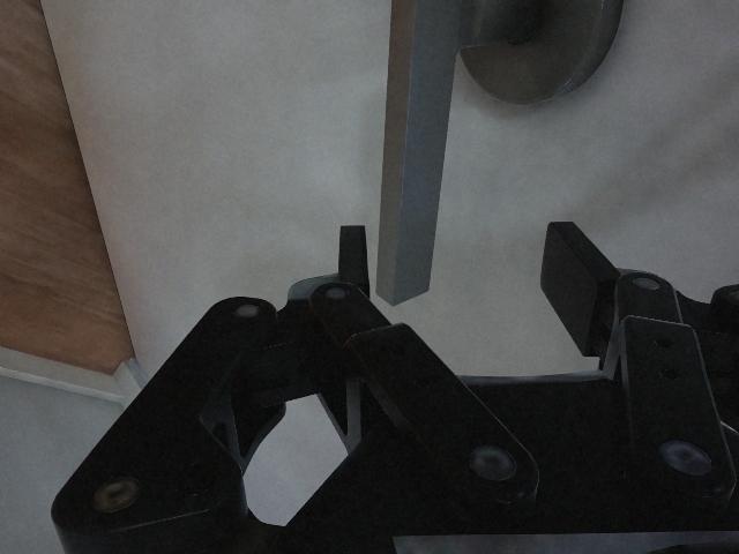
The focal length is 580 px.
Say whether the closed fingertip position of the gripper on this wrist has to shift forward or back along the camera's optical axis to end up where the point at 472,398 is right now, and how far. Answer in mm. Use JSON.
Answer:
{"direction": "back", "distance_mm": 87}

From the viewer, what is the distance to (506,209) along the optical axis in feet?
0.830

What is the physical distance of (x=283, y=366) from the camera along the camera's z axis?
4.79 inches

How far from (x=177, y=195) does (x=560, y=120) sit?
1.628 ft

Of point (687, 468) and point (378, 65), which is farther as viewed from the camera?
point (378, 65)

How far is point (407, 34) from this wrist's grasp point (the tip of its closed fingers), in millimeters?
67

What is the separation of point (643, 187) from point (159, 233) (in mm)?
647

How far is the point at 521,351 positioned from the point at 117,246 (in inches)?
34.63

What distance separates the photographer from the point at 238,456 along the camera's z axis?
4.28 inches

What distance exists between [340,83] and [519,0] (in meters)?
0.150

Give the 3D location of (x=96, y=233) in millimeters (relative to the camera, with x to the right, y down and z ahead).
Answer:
(-512, -81, 1084)

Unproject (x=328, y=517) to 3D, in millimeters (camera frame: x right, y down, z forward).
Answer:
(-5, 31, 75)

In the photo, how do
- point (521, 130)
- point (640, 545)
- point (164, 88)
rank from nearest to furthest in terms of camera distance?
point (640, 545)
point (521, 130)
point (164, 88)

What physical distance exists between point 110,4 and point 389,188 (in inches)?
21.41

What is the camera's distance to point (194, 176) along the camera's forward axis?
0.561m

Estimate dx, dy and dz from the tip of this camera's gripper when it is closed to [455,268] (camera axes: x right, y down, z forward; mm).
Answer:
(19, 3, 120)

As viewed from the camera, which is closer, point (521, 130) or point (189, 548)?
point (189, 548)

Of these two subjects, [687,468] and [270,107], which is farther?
[270,107]

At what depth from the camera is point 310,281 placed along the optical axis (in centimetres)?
14.0

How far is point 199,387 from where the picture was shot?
0.096 metres

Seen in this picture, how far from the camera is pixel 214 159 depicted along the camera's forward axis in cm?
50.7

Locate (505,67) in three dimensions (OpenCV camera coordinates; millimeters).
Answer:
(51, -78, 215)

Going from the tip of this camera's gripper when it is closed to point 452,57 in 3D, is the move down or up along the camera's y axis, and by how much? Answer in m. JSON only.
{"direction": "up", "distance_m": 0.063}

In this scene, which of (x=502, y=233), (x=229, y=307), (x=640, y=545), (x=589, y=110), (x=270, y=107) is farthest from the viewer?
(x=270, y=107)

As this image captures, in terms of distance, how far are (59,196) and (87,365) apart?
0.363 metres

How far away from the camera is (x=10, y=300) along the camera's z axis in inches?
40.92

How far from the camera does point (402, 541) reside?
0.225 feet
